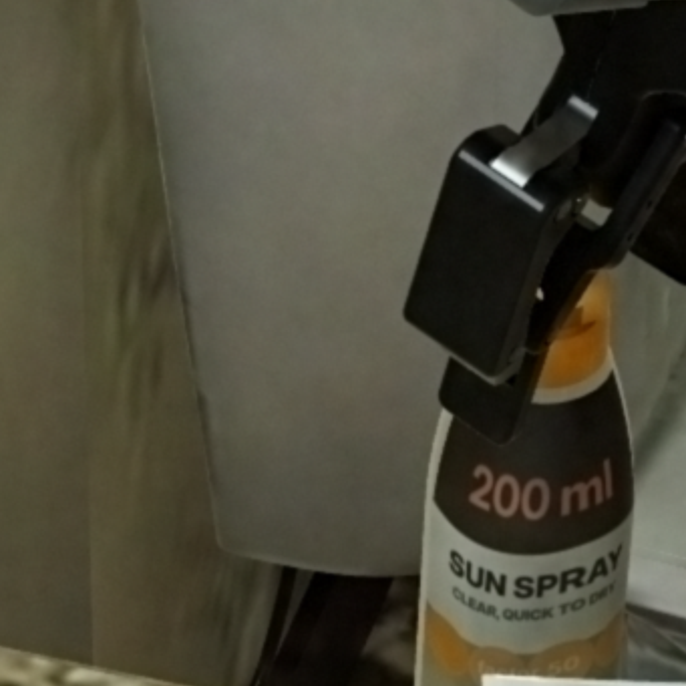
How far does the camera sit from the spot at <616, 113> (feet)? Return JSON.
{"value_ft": 4.0}
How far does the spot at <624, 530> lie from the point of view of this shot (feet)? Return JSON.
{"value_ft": 4.5}
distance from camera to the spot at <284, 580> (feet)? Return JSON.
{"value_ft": 8.0}
